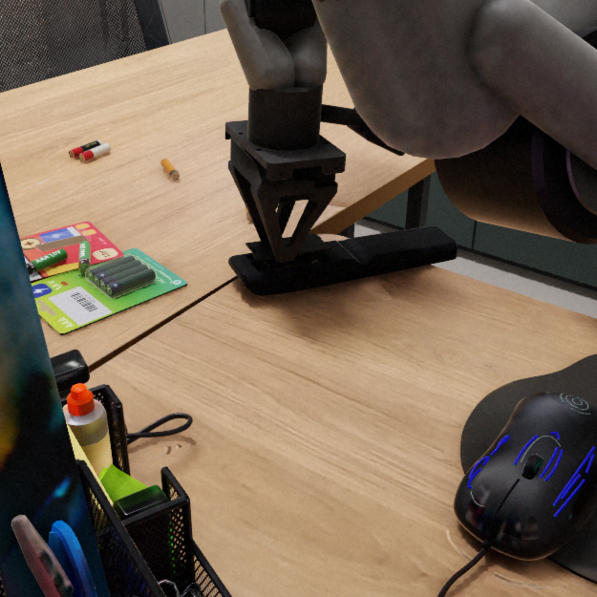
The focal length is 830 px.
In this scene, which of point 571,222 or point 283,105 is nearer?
point 571,222

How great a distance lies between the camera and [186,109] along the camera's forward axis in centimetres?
111.9

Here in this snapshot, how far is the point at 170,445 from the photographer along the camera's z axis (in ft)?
1.750

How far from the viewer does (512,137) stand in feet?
1.062

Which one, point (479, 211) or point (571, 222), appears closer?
point (571, 222)

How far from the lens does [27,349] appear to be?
1.136 feet

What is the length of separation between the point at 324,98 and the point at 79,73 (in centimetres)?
39.6

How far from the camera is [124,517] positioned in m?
0.401

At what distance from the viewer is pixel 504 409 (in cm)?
56.7

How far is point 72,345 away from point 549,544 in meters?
0.368

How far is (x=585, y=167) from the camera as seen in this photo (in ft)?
1.067

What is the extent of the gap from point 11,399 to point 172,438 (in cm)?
20.9

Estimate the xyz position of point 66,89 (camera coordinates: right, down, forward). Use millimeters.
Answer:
(-340, -307, 1193)

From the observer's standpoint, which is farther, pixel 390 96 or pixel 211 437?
pixel 211 437

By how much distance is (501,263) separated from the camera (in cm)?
232.0

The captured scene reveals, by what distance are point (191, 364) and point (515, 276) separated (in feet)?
5.835

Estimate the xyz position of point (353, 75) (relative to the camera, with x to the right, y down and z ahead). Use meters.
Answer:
(0.020, -0.082, 0.302)
